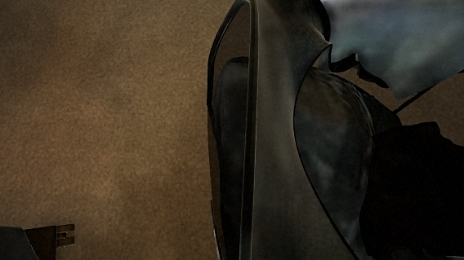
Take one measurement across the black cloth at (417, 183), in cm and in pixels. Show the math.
True size ~ 15.5 cm
Edges: (417, 124), (417, 258)
Size in the image = 258 - 124 = 134 px
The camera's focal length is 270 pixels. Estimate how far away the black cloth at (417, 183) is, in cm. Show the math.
Distance from the camera = focal length * true size / size in the image = 270 * 15.5 / 134 = 31.2 cm
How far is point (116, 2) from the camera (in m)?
0.88
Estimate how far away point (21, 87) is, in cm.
81.8
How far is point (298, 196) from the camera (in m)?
0.16
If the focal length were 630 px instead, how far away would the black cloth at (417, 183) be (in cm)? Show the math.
Distance from the camera = focal length * true size / size in the image = 630 * 15.5 / 134 = 72.9 cm
